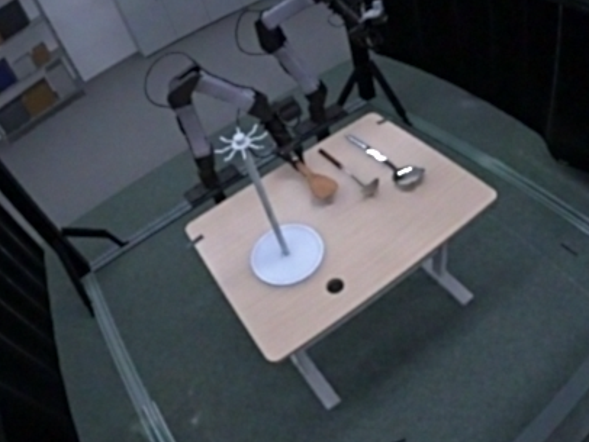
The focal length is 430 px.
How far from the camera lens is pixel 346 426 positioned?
4.671 ft

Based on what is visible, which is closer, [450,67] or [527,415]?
[527,415]

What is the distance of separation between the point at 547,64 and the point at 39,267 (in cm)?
298.9

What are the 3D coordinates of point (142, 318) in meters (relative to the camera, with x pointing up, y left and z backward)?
(-0.468, 0.724, -1.955)

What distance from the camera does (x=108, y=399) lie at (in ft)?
5.560

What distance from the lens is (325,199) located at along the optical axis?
1325 mm

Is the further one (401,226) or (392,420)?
(392,420)

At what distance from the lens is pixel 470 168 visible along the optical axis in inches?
81.79

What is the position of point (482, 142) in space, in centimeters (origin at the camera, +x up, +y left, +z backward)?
(42.2, -102.1, -217.8)

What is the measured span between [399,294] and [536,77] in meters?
1.310

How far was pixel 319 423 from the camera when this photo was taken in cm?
145.3

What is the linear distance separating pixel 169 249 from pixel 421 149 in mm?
1421

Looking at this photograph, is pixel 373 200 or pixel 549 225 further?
pixel 549 225

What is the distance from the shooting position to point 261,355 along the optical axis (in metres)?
1.693

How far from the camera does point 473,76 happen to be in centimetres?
233.2

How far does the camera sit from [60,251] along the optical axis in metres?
1.988

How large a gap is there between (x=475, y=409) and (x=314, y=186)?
3.163 ft
